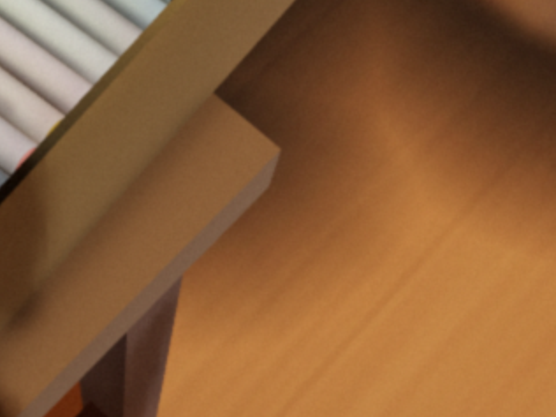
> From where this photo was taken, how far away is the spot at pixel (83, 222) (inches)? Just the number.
10.5
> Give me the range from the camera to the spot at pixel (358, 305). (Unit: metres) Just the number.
0.771
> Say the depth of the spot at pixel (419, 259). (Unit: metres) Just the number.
0.793
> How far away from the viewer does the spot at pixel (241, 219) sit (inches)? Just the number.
30.9
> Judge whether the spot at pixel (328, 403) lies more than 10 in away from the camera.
yes
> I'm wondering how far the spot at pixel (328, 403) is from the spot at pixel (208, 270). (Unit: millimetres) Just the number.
129
